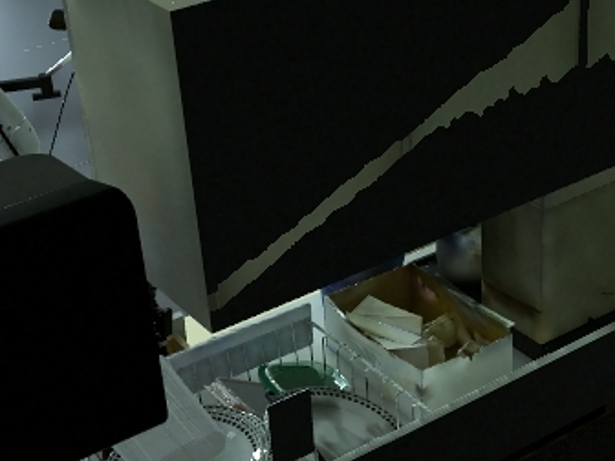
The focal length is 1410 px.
1. Tell me the distance from the camera to point (48, 81). A rough figure will do.
294 cm from the camera.
2. Which is at a greater distance from the camera, point (258, 449) or point (37, 196)?
Point (258, 449) is farther.
3. How far does the camera sit from point (193, 332)? A rough figure will do.
Estimated at 436 cm.
4. How much is the distance from point (37, 196) to point (258, 449)? A rough figure will do.
~69 cm
5. what depth is point (401, 83) at
A rough figure will do.
Around 195 cm.
6. What's the distance from my viewpoint to point (462, 443)? A rough figure will do.
That's 230 cm.
7. Give the depth of point (445, 192) relative to the camera. A rough figure will do.
The camera is 208 cm from point (445, 192).
